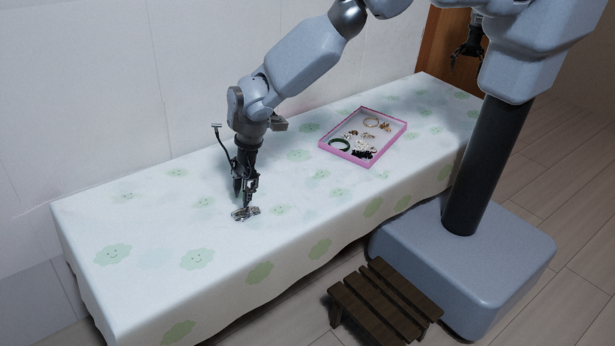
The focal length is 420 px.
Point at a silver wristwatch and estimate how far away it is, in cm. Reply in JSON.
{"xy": [250, 210], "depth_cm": 115.2}
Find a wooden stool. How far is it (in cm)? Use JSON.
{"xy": [374, 326], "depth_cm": 129.5}
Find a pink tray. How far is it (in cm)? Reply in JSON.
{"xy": [379, 144], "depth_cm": 147.5}
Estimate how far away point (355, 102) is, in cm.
171.0
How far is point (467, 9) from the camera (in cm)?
198.2
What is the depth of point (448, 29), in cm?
196.7
